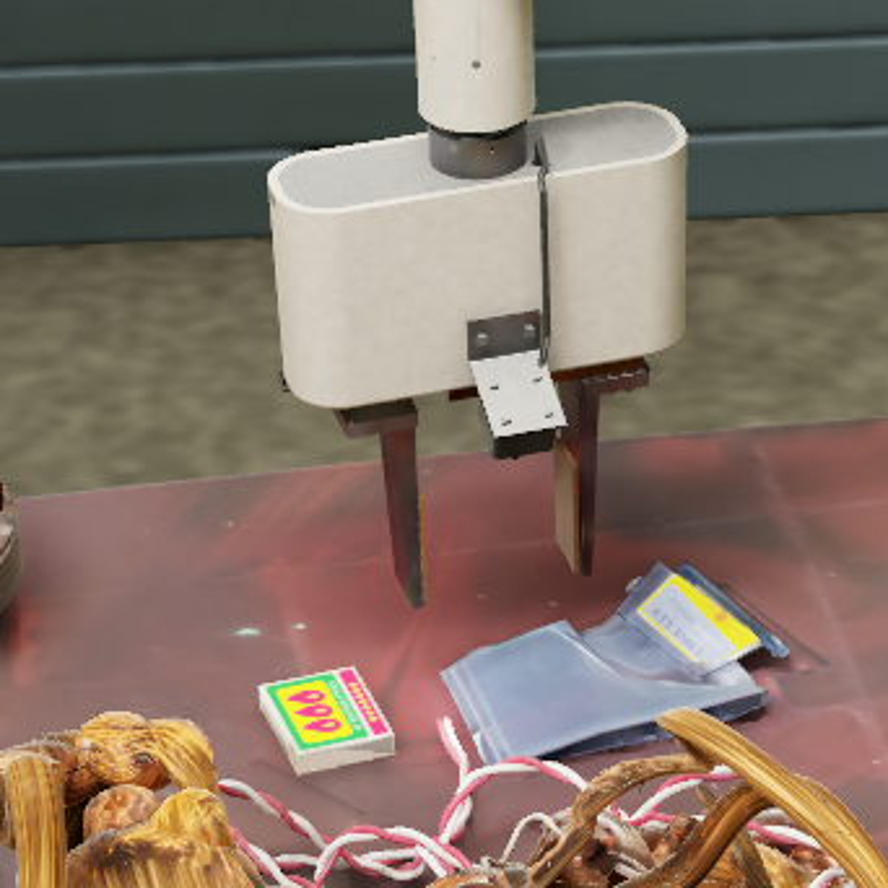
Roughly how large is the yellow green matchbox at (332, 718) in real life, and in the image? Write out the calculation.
Real size: about 4.1 cm
Edges: (272, 731), (378, 709)
Apparent size = sqrt((378 - 272)^2 + (731 - 709)^2) = 108 px
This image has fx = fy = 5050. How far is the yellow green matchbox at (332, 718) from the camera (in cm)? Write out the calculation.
Depth = focal length * real size / apparent size = 5050 * 4.1 / 108 = 191.7 cm
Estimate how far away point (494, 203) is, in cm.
180.4
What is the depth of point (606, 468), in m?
2.08
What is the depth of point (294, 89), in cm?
369.0
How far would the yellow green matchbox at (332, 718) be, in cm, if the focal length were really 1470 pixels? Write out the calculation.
Depth = focal length * real size / apparent size = 1470 * 4.1 / 108 = 55.8 cm
